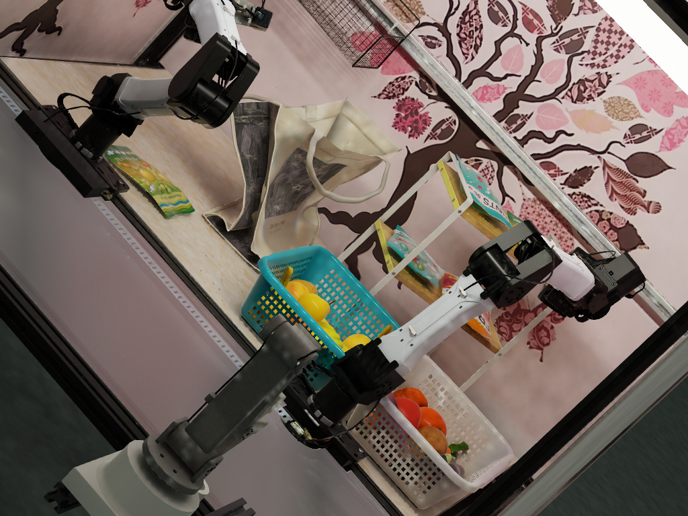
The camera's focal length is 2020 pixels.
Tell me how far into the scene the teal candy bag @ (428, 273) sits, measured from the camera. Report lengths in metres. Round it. about 3.8 m
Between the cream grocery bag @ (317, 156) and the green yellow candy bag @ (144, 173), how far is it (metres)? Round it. about 0.3 m
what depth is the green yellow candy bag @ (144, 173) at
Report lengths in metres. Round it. about 3.6 m
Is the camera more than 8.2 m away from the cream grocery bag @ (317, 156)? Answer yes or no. no
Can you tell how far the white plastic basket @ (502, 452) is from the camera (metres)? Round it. about 3.6 m
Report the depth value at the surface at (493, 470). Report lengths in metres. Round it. about 3.5 m
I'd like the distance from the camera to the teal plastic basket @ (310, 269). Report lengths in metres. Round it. about 3.7 m
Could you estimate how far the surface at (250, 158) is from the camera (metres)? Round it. about 3.7 m
